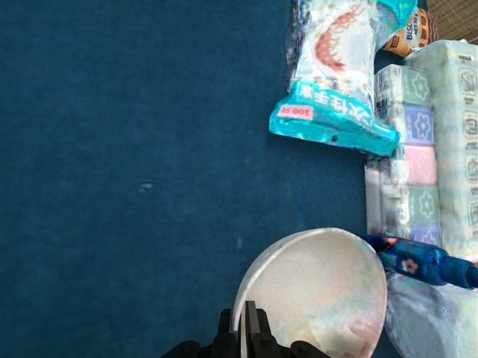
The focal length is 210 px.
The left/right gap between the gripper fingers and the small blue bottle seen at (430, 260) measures 187 mm to the right.
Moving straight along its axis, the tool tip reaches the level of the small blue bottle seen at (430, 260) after 63 mm.
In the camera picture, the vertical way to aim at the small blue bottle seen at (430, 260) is up.
